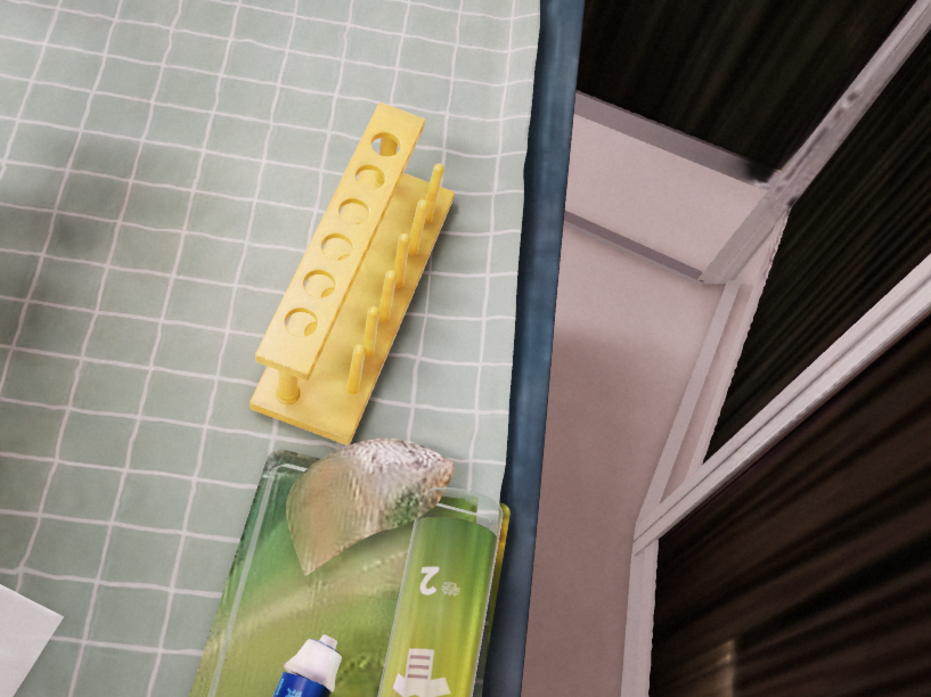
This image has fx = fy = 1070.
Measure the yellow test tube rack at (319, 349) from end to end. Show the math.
Physical span ≈ 24.3 cm
Opposite edges: (291, 424), (422, 117)
Span in pixels = √((422 - 291)² + (424 - 117)²) = 334 px
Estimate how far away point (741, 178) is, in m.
1.520
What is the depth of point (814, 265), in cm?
124.3
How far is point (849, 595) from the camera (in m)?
0.880
